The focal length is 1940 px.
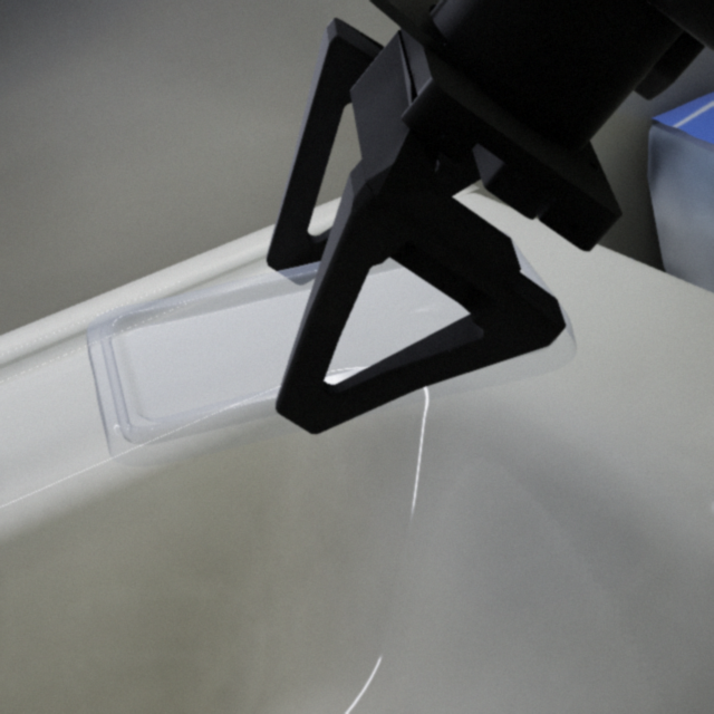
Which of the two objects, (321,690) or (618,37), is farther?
(321,690)

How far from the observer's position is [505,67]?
20.15 inches

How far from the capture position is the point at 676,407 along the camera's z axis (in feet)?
2.307

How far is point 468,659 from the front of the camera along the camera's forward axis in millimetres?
726

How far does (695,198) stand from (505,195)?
430 millimetres

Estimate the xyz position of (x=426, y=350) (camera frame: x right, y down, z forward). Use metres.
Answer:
(0.019, -0.002, 0.520)

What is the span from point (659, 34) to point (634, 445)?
211 mm

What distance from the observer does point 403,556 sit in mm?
760

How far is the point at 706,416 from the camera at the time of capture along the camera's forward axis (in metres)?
0.694

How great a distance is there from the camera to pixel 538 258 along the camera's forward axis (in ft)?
2.739

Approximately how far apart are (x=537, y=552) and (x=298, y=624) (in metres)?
0.113

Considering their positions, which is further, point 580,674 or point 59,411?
point 59,411

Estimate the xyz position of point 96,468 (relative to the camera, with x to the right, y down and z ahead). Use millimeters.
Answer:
(-99, 42, 741)

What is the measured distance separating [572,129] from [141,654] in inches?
12.54

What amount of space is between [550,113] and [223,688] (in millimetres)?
332

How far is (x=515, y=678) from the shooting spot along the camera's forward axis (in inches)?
27.72

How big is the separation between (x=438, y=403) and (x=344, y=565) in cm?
7.5

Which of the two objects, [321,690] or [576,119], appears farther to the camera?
[321,690]

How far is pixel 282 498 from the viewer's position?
769mm

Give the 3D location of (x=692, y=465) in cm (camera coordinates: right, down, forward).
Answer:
(11.5, 3.7, 66.8)

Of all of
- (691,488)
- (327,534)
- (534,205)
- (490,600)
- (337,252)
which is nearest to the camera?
(337,252)

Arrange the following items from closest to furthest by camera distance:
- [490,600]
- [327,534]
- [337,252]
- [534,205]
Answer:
1. [337,252]
2. [534,205]
3. [490,600]
4. [327,534]

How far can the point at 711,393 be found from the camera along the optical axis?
2.322 ft
